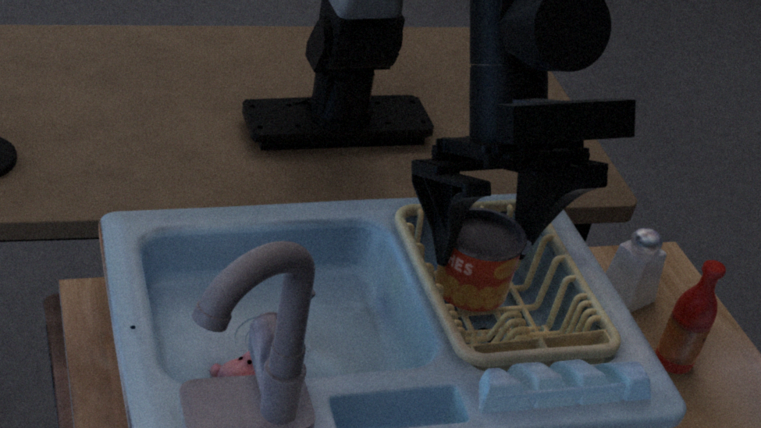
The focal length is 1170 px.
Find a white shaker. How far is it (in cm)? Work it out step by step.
Pixel: (638, 275)
Endpoints: (611, 263), (660, 275)
Apparent span = √((660 - 611)² + (275 - 263)²) = 50 px
True span ≈ 4.4 cm
Distance from the camera = focal length · true span / apparent span = 1170 · 4.4 / 50 = 103.0 cm
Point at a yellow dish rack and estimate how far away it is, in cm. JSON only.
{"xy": [560, 344], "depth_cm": 87.9}
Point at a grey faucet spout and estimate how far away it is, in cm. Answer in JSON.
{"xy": [216, 315], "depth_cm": 65.0}
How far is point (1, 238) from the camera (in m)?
1.105
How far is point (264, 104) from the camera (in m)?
1.257
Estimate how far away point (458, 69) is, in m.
1.398
